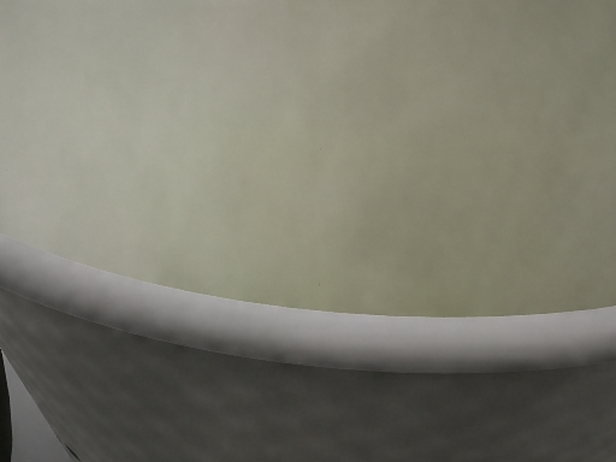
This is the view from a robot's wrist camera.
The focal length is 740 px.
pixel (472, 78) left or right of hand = right
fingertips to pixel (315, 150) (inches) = 1.6
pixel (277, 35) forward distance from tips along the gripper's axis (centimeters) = 1.2
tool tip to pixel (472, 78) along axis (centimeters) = 1.0
